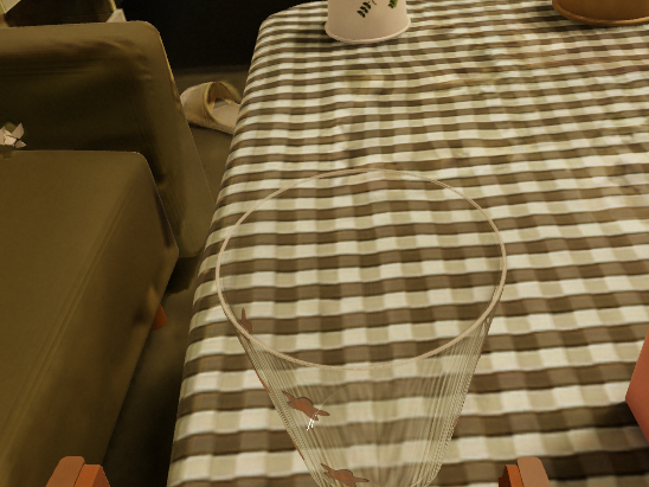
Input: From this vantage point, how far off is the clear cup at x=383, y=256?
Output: 7.6 inches
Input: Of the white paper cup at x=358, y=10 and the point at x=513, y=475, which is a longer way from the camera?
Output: the white paper cup at x=358, y=10
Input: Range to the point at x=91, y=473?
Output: 4.0 inches
